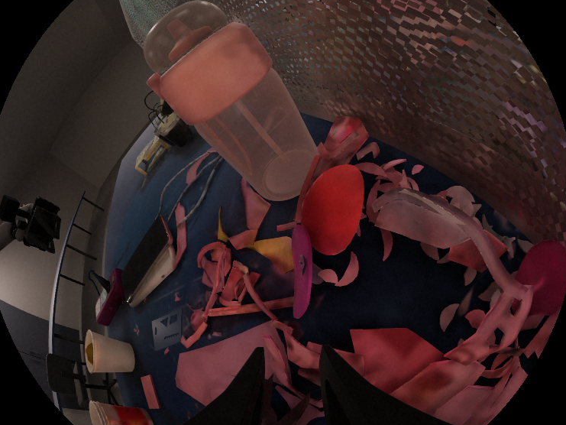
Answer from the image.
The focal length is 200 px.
depth reading for the magenta disc at (303,281)	5 inches
depth reading for the paper cup at (121,356)	7 inches
depth reading for the black smartphone at (132,282)	10 inches
depth reading for the point at (428,389)	3 inches
depth reading for the point at (260,252)	8 inches
depth reading for the point at (466,316)	3 inches
straight-line distance the point at (428,389) to the magenta disc at (303,281)	5 inches
depth of the point at (139,279)	10 inches
